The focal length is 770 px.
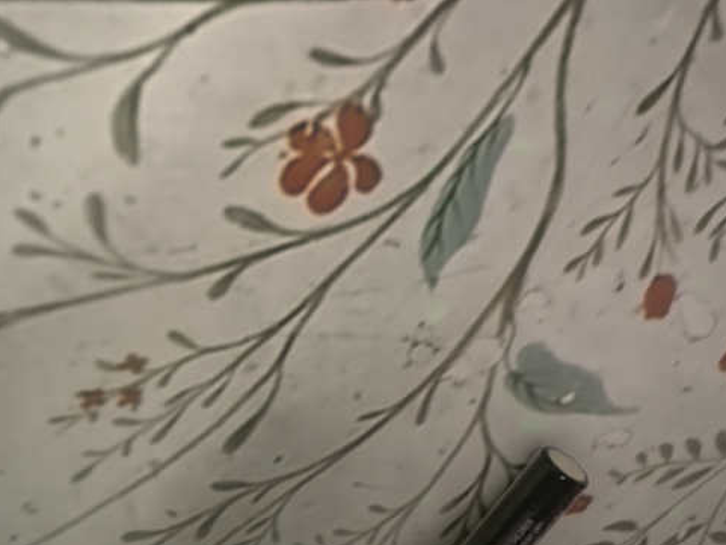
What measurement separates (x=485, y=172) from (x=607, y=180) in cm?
2.1

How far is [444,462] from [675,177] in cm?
6.4

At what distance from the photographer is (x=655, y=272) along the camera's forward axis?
13.4 cm

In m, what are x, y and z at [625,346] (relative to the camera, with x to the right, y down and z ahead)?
(0.047, 0.013, 0.141)

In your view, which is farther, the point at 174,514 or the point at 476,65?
the point at 174,514

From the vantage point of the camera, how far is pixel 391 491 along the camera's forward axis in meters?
0.144

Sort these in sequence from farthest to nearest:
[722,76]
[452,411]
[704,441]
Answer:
1. [704,441]
2. [452,411]
3. [722,76]

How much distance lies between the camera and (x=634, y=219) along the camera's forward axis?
0.416 ft

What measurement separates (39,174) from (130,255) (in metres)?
0.016

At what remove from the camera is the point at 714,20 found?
0.112 m

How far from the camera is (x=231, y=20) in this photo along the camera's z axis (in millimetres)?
93

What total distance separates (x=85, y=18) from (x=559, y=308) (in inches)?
3.42

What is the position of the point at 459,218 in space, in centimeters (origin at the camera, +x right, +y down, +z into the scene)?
(1.5, -0.8, 11.7)

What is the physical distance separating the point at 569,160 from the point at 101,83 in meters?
0.068

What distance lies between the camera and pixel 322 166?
0.350 feet

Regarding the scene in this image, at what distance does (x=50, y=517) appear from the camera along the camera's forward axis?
0.410ft

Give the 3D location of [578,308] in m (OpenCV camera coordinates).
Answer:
(0.037, 0.006, 0.133)

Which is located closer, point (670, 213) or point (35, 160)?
point (35, 160)

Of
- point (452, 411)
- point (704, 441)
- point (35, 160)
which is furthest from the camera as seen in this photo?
point (704, 441)

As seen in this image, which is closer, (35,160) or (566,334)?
(35,160)

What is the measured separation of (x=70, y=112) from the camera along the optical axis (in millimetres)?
93

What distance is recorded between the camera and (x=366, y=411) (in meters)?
0.132

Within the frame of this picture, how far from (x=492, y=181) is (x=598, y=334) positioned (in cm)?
4.0
